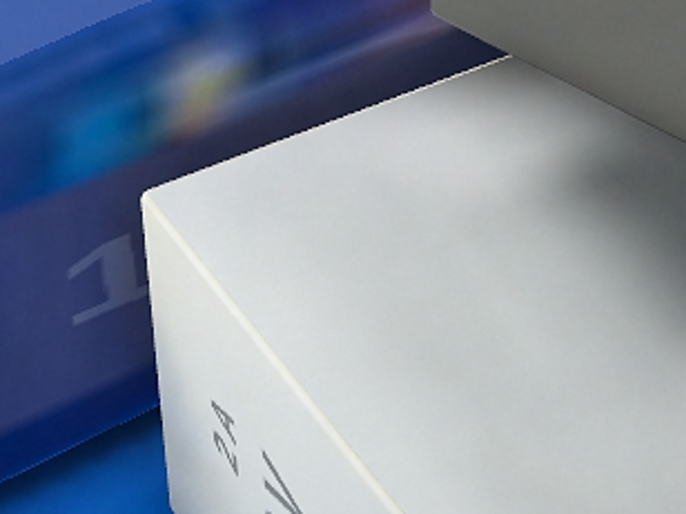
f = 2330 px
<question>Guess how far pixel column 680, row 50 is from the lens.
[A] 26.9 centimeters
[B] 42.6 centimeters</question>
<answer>B</answer>
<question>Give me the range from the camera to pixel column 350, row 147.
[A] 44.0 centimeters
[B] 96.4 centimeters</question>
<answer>A</answer>
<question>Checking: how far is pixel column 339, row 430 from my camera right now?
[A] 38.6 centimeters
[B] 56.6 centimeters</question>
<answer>A</answer>
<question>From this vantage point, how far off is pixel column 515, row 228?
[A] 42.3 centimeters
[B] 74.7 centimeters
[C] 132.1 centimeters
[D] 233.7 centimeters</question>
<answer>A</answer>
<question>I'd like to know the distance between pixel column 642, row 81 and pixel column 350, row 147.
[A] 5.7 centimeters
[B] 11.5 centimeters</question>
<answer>A</answer>
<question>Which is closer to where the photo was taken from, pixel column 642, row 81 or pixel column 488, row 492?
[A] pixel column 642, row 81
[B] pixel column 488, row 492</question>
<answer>B</answer>
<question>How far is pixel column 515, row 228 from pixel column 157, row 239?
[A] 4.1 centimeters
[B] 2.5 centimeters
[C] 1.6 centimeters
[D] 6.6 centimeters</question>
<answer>D</answer>
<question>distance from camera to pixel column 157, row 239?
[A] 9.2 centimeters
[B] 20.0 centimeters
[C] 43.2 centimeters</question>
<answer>C</answer>
